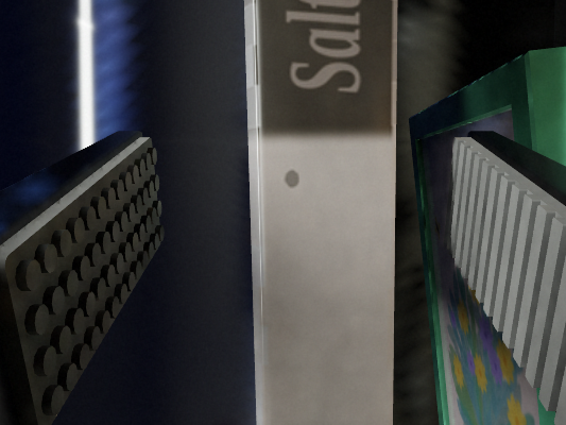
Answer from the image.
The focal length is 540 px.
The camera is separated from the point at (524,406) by 0.155 m.
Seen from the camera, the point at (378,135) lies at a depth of 0.091 m.
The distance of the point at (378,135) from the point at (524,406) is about 0.109 m.
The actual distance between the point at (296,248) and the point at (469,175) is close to 0.032 m.
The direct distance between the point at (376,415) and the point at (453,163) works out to 0.048 m.
